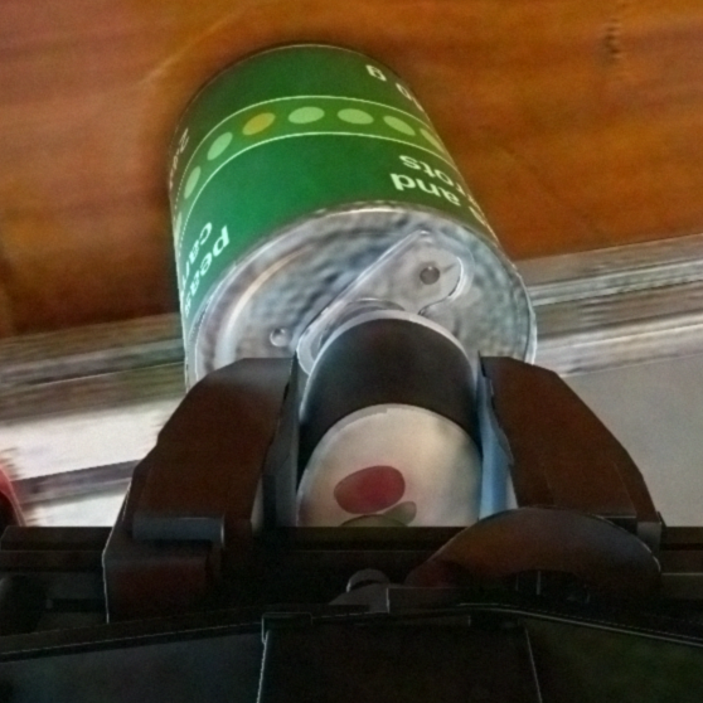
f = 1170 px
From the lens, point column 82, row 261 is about 28.5 cm away.
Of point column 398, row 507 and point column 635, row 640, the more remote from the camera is point column 398, row 507.
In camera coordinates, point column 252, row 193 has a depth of 21.3 cm.
